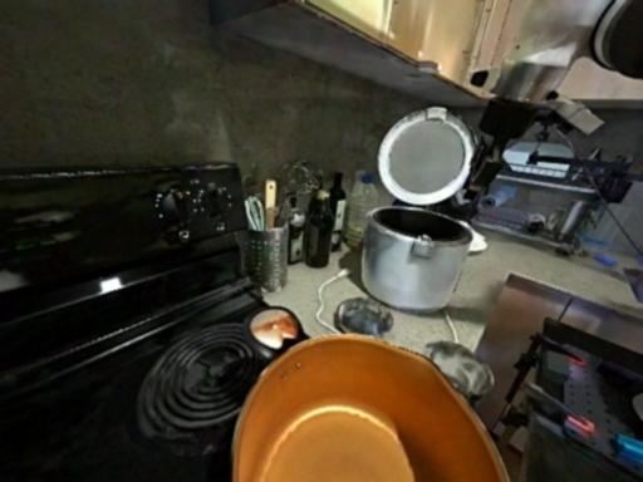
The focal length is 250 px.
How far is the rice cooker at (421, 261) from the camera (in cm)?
61.4
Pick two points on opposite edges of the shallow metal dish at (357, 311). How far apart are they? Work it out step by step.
Actual size ≈ 13.2 cm
Edges: (336, 312), (393, 321)
Size in the image = √((393 − 336)² + (321 − 312)²) = 58 px
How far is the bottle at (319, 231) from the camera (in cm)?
80.3
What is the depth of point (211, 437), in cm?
34.2
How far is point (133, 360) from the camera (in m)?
0.44
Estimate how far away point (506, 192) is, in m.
1.37
